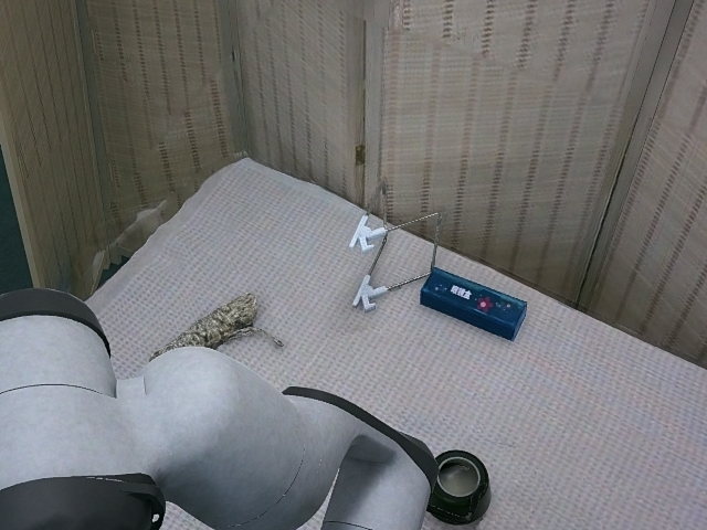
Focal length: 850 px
Estimate the distance that separates pixel 655,500 and the metal wire rack at 361,234. In meters, please. Roughly is fine. Answer: about 0.6m
distance camera the dark blue box at 484,313
In meters, please. Roughly is fine. Answer: about 1.4m
Camera distance of the metal wire rack at 361,234? In meters, please. Roughly is fine. Answer: about 1.3m
